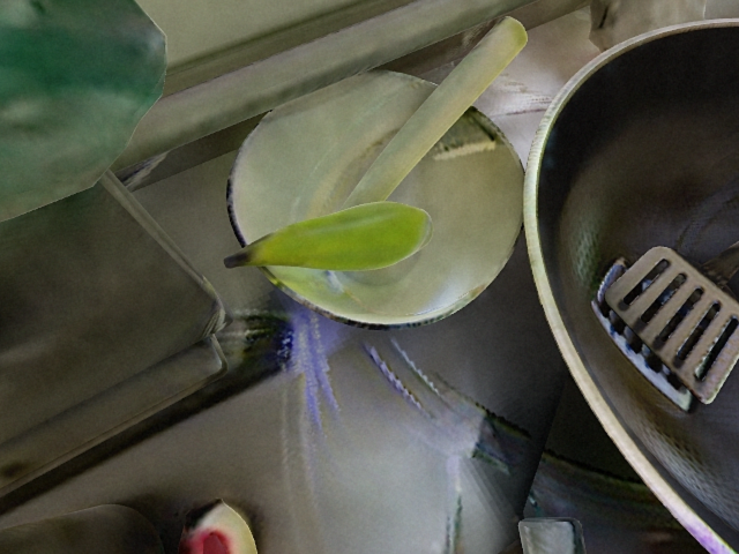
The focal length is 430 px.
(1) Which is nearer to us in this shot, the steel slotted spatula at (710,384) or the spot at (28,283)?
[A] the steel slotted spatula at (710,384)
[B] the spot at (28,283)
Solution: [B]
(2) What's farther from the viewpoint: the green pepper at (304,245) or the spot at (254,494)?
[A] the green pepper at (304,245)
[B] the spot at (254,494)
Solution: [B]
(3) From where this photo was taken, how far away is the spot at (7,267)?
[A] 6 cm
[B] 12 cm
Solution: [B]
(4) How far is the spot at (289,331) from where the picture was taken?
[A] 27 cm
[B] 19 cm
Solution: [A]
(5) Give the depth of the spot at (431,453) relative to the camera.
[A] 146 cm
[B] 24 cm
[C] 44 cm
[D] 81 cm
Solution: [B]
